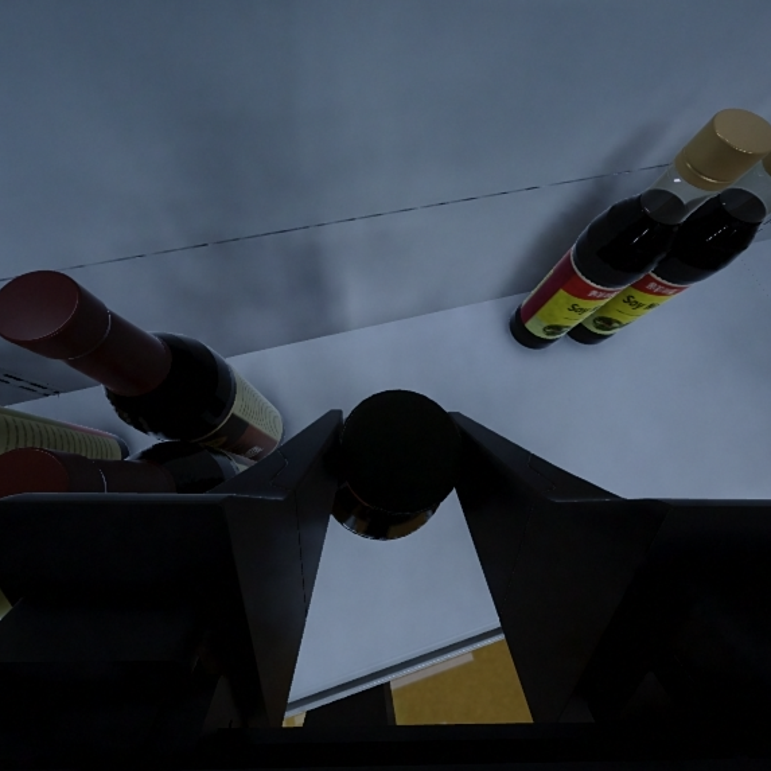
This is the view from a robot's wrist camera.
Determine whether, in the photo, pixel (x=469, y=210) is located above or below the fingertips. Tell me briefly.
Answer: Pixel (x=469, y=210) appears above the fingertips in the photo.
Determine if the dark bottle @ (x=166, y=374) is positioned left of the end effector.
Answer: Yes.
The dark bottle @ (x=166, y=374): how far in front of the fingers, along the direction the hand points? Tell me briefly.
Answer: 0.068 m more.
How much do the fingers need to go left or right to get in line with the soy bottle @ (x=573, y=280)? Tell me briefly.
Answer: My estimate is 0.176 m right.
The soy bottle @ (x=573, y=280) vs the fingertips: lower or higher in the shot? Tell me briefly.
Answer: The soy bottle @ (x=573, y=280) is higher in the shot.
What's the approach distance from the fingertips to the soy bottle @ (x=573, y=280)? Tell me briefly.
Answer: Something like 0.201 m.
